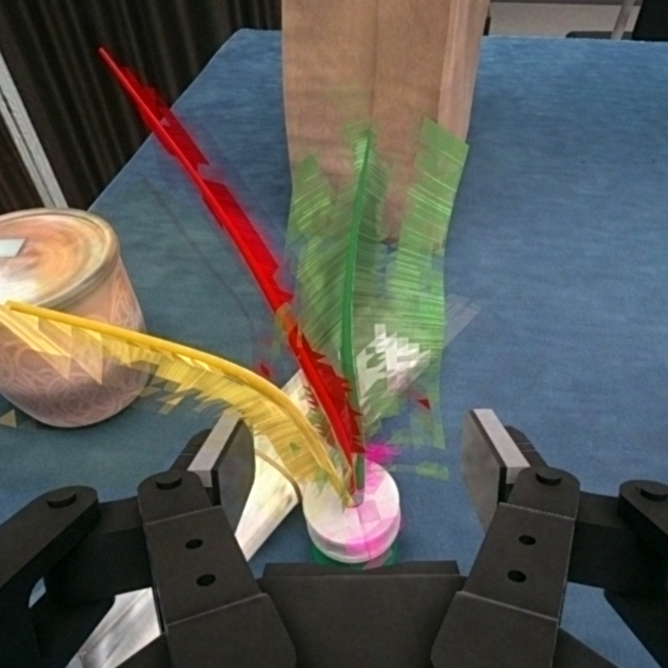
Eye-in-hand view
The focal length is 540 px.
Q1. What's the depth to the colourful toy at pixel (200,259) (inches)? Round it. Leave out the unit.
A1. 4

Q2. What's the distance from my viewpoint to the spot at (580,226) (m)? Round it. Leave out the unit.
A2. 0.41

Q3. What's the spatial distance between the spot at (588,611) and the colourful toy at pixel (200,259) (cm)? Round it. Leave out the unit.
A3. 21

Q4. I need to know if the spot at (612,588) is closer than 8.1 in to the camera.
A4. Yes

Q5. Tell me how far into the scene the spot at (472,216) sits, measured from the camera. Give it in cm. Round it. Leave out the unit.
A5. 42

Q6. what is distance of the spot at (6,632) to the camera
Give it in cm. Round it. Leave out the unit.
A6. 8

